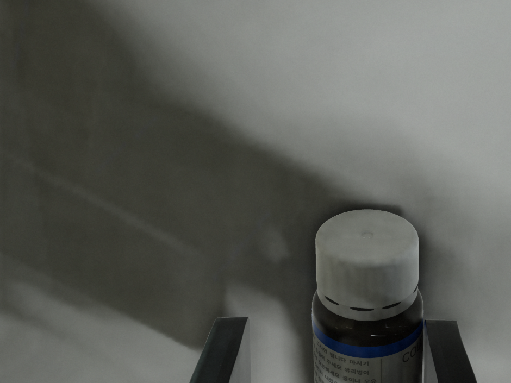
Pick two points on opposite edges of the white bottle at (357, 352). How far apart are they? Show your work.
Actual span: about 2.3 cm
Edges: (313, 352), (422, 352)
Span in pixels = 422 - 313 = 109 px
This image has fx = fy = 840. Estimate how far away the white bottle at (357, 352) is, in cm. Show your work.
Depth = focal length * actual span / span in pixels = 840 * 2.3 / 109 = 17.7 cm
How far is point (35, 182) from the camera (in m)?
0.18
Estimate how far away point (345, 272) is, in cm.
16.5
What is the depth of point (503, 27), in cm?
16.9
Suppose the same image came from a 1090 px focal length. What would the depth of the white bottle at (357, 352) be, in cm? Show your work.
Depth = focal length * actual span / span in pixels = 1090 * 2.3 / 109 = 23.0 cm
